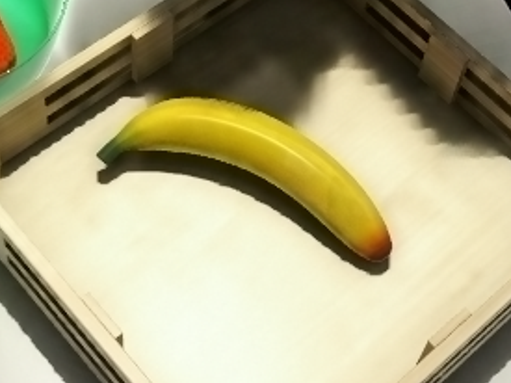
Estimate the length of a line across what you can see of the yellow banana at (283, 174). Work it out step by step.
Physical size ~ 15.8 cm
Edge pixels: (130, 119), (377, 208)
Size in the image = sqrt((377 - 130)**2 + (208 - 119)**2) = 263 px
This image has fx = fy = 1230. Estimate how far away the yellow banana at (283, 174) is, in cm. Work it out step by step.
Depth = focal length * physical size / size in the image = 1230 * 15.8 / 263 = 73.9 cm
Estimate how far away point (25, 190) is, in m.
0.742
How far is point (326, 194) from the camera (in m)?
0.726
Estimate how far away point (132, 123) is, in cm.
74.7
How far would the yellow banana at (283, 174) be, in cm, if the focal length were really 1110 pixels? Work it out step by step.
Depth = focal length * physical size / size in the image = 1110 * 15.8 / 263 = 66.7 cm
